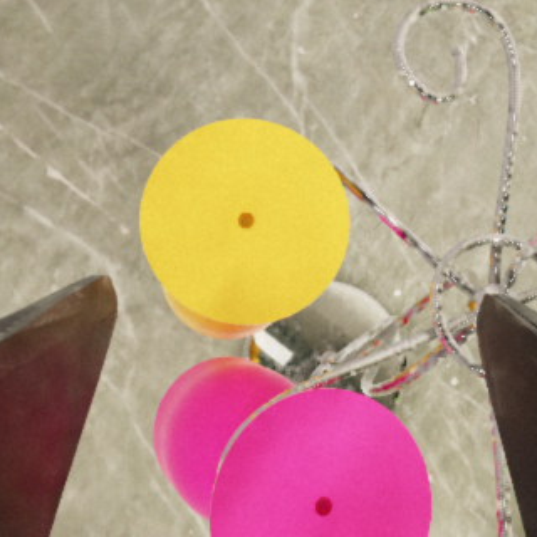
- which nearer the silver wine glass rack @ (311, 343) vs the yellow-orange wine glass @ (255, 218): The yellow-orange wine glass
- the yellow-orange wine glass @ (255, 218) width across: 0.075 meters
